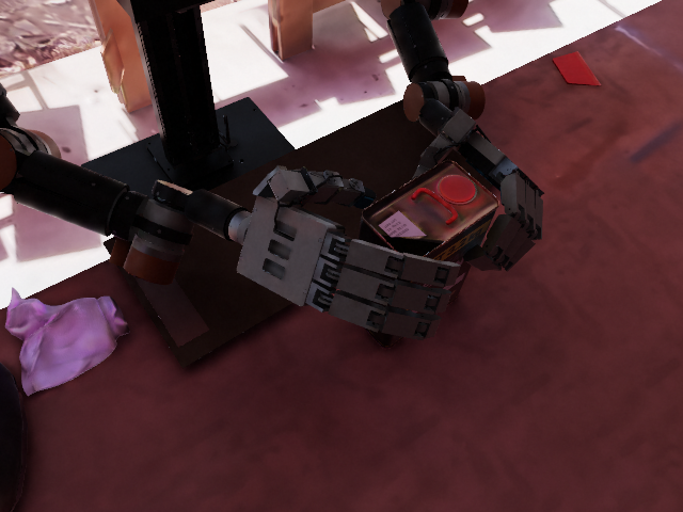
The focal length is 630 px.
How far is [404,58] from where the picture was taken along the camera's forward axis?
1.117 meters

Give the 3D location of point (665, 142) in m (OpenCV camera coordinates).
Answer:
(0.641, -0.225, 1.235)

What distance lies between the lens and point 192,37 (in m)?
1.416

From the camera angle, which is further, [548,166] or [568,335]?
[548,166]

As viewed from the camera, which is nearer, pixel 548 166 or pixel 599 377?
pixel 599 377

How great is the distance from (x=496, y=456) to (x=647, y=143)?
0.732 meters

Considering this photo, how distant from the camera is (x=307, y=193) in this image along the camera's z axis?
74.4 centimetres

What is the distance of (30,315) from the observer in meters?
0.899

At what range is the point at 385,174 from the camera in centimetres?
112.1

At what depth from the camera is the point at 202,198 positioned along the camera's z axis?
820mm

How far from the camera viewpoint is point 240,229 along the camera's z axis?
0.779 meters

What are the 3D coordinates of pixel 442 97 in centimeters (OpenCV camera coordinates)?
(17.0, -26.7, 106.0)

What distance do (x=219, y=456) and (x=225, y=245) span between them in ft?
1.089

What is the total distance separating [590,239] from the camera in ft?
3.560

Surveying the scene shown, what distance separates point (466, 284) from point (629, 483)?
0.365m

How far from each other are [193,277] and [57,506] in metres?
0.357

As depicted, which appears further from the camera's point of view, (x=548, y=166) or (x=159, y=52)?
(x=159, y=52)
